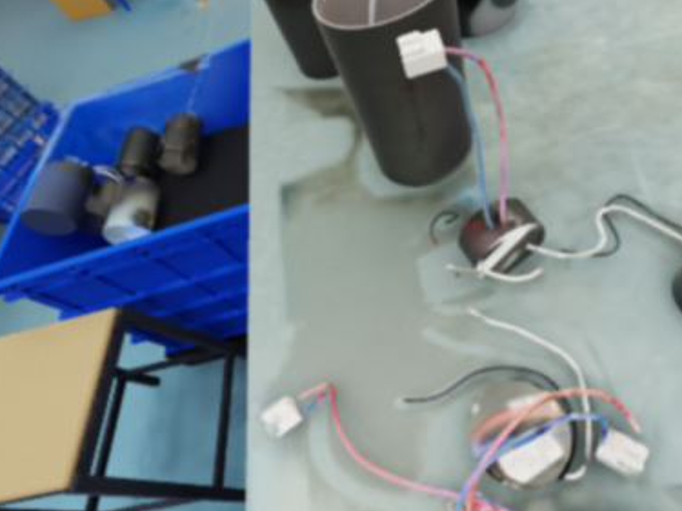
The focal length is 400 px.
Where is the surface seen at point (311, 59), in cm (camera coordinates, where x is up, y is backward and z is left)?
(23.3, -46.7, 2.9)

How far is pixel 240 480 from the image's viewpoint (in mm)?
1143

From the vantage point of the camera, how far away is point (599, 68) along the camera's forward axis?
1.142ft

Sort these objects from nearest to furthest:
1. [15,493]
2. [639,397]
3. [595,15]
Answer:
[639,397] < [595,15] < [15,493]

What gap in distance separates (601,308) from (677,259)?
2.58 inches

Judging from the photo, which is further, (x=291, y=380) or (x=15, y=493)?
(x=15, y=493)

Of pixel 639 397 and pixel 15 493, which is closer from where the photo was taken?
pixel 639 397

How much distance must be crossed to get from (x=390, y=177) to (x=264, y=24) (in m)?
0.40

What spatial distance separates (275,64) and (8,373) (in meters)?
0.80

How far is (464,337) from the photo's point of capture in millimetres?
282

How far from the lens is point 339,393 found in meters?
0.30

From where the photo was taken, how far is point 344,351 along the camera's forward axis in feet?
1.02

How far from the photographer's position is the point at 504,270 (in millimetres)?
283

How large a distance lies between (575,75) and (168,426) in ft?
4.48

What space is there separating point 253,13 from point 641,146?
0.59m

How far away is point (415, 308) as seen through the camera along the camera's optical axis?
0.31 meters

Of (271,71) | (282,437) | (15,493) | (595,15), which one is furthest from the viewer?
(15,493)

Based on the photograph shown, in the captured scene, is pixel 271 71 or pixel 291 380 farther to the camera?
pixel 271 71

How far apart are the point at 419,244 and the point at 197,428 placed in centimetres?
115.3

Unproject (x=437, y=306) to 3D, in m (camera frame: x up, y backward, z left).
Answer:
(-0.038, -0.300, -0.077)

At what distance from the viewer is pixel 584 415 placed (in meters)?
0.20

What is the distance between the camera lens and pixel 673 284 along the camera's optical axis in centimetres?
23.7

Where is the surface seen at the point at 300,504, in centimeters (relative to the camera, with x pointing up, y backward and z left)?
(-15.8, -27.5, 2.1)
